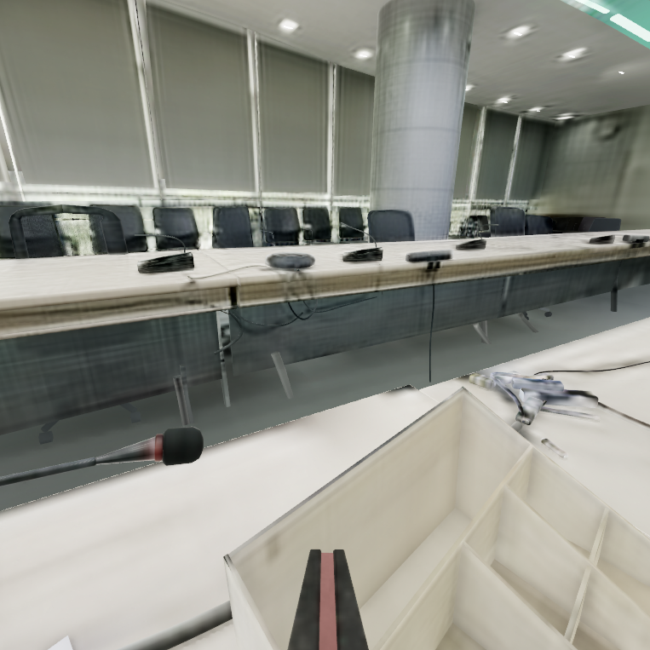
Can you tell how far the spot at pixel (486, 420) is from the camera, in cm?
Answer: 28.4 cm
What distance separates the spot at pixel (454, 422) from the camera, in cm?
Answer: 29.2 cm
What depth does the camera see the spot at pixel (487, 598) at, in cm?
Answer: 18.2 cm
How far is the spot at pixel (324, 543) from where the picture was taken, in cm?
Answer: 19.7 cm
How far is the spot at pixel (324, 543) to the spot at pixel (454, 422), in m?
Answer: 0.151 m
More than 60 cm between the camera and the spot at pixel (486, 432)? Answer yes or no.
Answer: no
